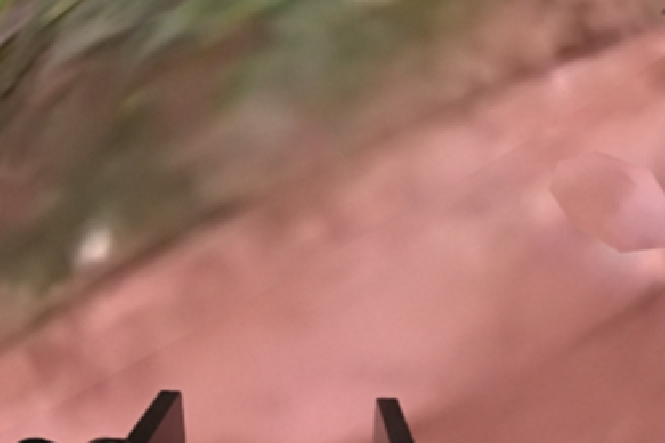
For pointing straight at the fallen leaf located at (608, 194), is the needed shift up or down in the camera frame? up
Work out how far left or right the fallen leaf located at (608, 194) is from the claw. 15.1 cm to the right
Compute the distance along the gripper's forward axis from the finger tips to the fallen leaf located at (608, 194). 5.0 cm
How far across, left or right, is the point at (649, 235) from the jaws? 17.9 cm to the right
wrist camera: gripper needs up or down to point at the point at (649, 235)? up
